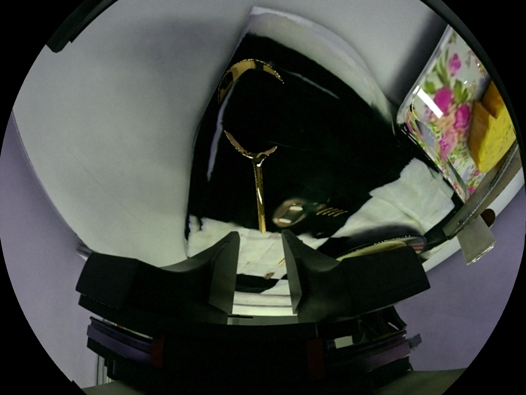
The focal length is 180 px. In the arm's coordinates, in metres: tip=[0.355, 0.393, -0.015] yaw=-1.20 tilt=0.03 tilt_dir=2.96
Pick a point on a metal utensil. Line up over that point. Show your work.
Metal utensil: at (257, 159)
Where the gripper would land: (259, 208)
Gap right in the picture ≈ 0.002 m
Gap up in the picture ≈ 0.051 m
Picture right, in the arm's axes = (cos(yaw), sin(yaw)) = (cos(-1.20), sin(-1.20)) = (0.362, -0.932)
Picture up, in the arm's axes = (-sin(yaw), cos(yaw)) = (0.932, 0.362)
Move = gap right × picture right + gap up × picture up = 0.002 × (0.362, -0.932) + 0.051 × (0.932, 0.362) = (0.048, 0.017) m
Target = tip + move = (0.355, 0.393) + (0.048, 0.017) = (0.403, 0.410) m
Distance to move = √(0.048² + 0.017²) = 0.051 m
Lined up already (within 0.02 m)? 0.051 ≥ 0.02, so no
